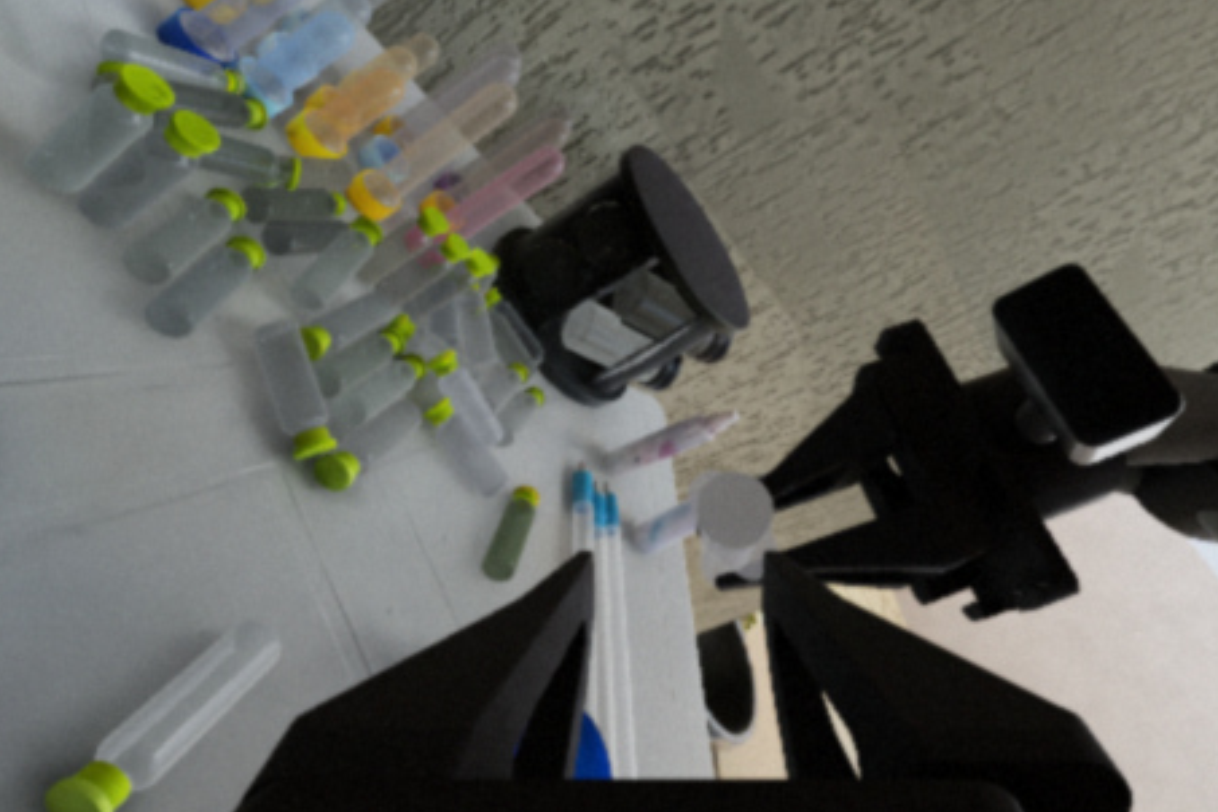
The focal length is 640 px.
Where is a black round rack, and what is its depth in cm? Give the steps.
Pixel: (643, 192)
Edge pixels: (573, 202), (662, 365)
Apparent size = sqrt((662 - 573)**2 + (365 - 202)**2) = 186 px
Physical size ~ 15.5 cm
Distance = focal length * physical size / apparent size = 640 * 15.5 / 186 = 53.3 cm
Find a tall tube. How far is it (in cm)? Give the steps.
Pixel: (479, 116)
Edge pixels: (371, 195), (514, 94)
Apparent size = sqrt((514 - 371)**2 + (195 - 94)**2) = 175 px
Physical size ~ 11.5 cm
Distance = focal length * physical size / apparent size = 640 * 11.5 / 175 = 42.1 cm
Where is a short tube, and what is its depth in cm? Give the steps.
Pixel: (350, 114)
Edge pixels: (316, 139), (392, 72)
Apparent size = sqrt((392 - 316)**2 + (139 - 72)**2) = 101 px
Physical size ~ 6.4 cm
Distance = focal length * physical size / apparent size = 640 * 6.4 / 101 = 40.6 cm
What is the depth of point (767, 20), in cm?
60.8
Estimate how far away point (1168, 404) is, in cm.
13.9
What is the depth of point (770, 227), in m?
0.753
